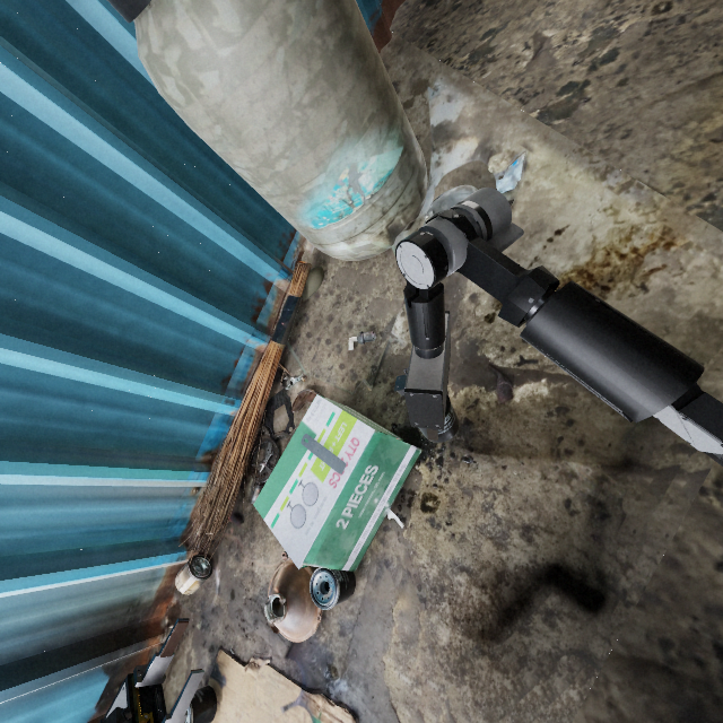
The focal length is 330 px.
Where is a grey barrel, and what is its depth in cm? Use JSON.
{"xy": [273, 119], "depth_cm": 55.0}
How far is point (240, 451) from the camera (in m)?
0.860
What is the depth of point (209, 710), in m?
0.690
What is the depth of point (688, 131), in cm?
59.7
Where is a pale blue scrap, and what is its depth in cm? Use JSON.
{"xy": [508, 177], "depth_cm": 75.7}
